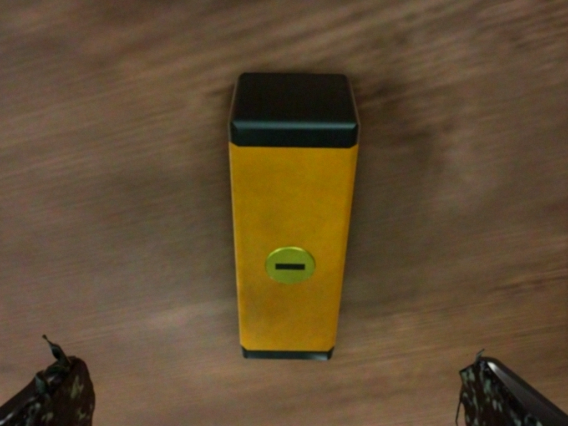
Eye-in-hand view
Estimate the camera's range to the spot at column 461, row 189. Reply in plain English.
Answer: From the viewpoint of this photo, the spot at column 461, row 189 is 14.1 centimetres away.
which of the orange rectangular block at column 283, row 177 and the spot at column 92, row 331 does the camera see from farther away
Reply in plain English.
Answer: Comparing how far the orange rectangular block at column 283, row 177 and the spot at column 92, row 331 are from the camera, the farther is the spot at column 92, row 331.
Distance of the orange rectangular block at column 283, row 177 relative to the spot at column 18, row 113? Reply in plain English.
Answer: Between the spot at column 18, row 113 and the orange rectangular block at column 283, row 177, the distance is 6.9 centimetres.
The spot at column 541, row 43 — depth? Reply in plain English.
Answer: The distance from the camera to the spot at column 541, row 43 is 11.6 centimetres.
